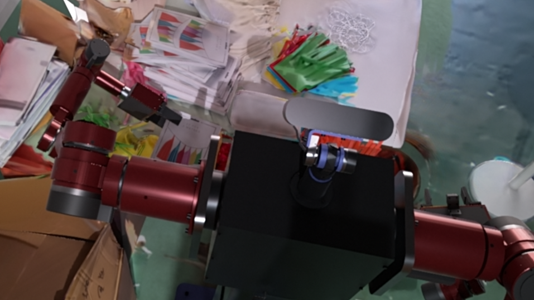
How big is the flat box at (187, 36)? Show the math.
Physical size ≈ 25.3 cm
Endpoints: (148, 26), (228, 48)
Size in the image = sqrt((228 - 148)^2 + (48 - 26)^2) = 83 px
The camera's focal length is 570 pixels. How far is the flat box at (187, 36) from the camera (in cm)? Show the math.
Depth = focal length * physical size / size in the image = 570 * 25.3 / 83 = 173.7 cm
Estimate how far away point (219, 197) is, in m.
1.005
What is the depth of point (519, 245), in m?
0.996
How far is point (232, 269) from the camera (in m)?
1.084
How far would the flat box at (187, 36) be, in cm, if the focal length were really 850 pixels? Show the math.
Depth = focal length * physical size / size in the image = 850 * 25.3 / 83 = 259.1 cm
